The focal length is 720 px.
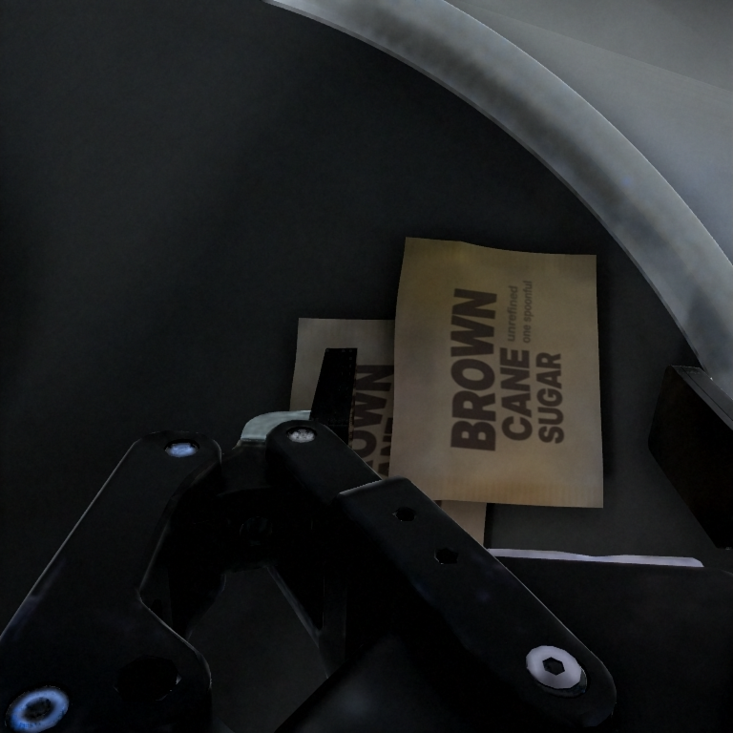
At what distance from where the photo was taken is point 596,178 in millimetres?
186

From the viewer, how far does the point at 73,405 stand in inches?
7.50

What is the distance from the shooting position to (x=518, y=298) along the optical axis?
18.0 cm

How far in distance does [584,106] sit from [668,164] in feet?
0.15

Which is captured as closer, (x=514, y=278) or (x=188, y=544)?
(x=188, y=544)

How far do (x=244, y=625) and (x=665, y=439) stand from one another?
10.9 cm

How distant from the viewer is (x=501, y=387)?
17.5 centimetres

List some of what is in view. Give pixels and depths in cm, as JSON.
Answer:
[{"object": "sugar packet", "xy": [482, 363], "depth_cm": 17.6}]

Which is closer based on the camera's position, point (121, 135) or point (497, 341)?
point (497, 341)

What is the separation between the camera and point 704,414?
14.1 cm

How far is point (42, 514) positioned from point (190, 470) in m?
0.10

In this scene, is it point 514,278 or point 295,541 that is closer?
point 295,541

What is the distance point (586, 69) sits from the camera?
22.1cm

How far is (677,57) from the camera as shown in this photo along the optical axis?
0.722 feet

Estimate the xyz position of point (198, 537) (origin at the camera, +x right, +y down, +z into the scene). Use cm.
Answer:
(-2.7, 2.7, 11.4)

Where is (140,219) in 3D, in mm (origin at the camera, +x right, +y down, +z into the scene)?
(-62, -40, 198)

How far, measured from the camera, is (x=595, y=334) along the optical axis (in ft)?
0.59

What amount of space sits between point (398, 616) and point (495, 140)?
14.5 centimetres
